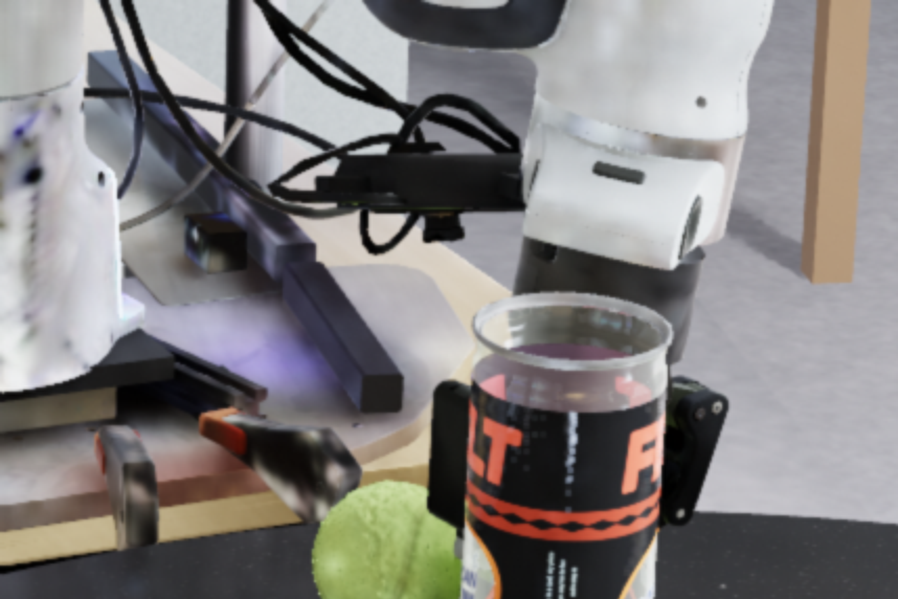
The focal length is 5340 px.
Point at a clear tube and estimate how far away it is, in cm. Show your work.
Position in the image: (562, 449)
Edge pixels: (463, 569), (654, 578)
Size in pixels = √((654 - 463)² + (578 - 569)²) = 191 px
Real size ≈ 7.4 cm
Depth = focal length × real size / size in pixels = 5340 × 7.4 / 191 = 206.9 cm
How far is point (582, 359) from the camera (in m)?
2.091
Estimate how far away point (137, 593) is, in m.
2.326
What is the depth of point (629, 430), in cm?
203.2
